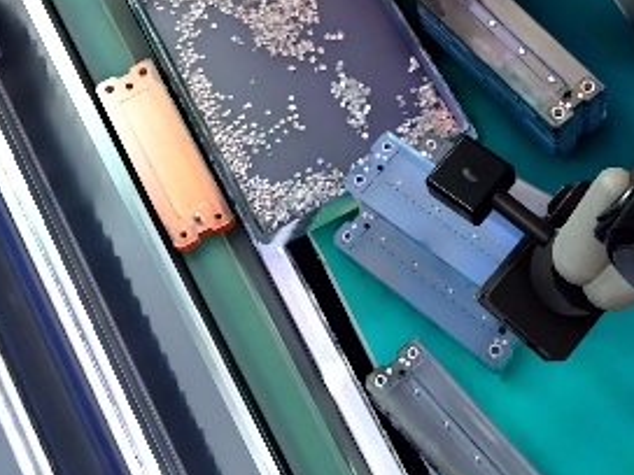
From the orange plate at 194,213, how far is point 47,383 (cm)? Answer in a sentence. The estimated distance from point 47,383 to the orange plate at 194,213 is 18 cm.
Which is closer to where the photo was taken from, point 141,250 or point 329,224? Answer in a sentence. Of point 141,250 and point 329,224, the lower depth value goes to point 329,224.
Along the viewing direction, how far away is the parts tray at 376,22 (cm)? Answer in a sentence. From the lens, the parts tray at 376,22 is about 141 cm away.
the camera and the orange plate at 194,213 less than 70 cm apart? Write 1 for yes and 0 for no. 0
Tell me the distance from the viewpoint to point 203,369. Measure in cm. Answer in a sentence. The depth of point 203,369 is 155 cm.
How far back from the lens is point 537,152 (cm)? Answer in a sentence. In camera coordinates, point 537,152 has a depth of 135 cm.
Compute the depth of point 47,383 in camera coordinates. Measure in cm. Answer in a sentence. The estimated depth of point 47,383 from the camera is 137 cm.
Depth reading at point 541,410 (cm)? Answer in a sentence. Relative to the camera, point 541,410 sits at a depth of 128 cm.
